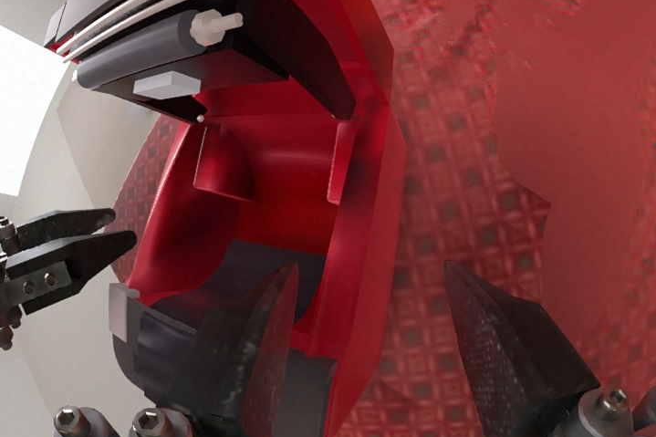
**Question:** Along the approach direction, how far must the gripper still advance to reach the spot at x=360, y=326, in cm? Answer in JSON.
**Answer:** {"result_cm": 0.8}

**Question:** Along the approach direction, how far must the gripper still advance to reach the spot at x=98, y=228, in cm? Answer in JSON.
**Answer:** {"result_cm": 3.8}

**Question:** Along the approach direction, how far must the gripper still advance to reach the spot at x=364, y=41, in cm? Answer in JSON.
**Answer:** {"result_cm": 0.7}

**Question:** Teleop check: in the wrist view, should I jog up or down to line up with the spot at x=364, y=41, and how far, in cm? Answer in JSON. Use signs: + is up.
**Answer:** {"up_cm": 6.7}

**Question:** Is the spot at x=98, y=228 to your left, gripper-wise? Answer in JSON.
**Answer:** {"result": true}

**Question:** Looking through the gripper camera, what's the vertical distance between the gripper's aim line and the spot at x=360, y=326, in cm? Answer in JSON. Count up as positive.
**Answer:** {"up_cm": -2.8}

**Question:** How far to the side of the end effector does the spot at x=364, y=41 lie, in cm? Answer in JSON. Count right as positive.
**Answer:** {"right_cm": -0.2}

